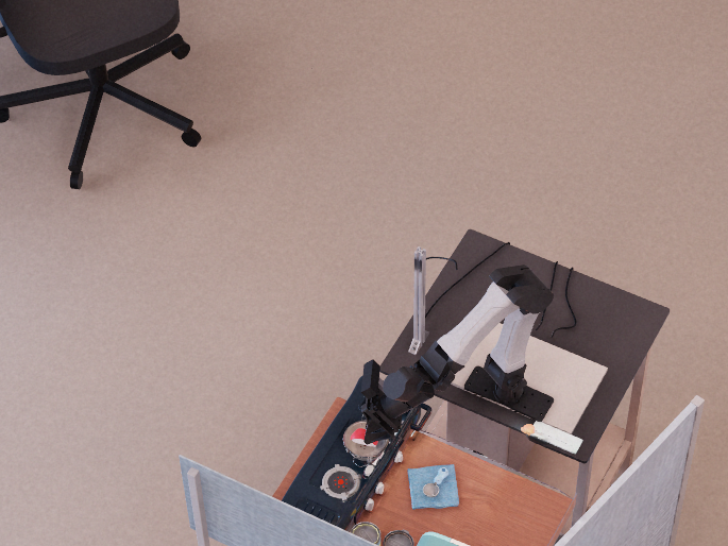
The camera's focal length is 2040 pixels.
Operator: Where along the depth axis is the spot at pixel (193, 188), counting from the camera?
Robot: 597 centimetres.
Operator: Is it the blue rag at (415, 475) or the spot at pixel (300, 301) that's farther from the camera?
Robot: The spot at pixel (300, 301).
Operator: does the spot at pixel (610, 437) sit closer to the lens than the spot at pixel (386, 166) does
(Y/N)
Robot: Y.
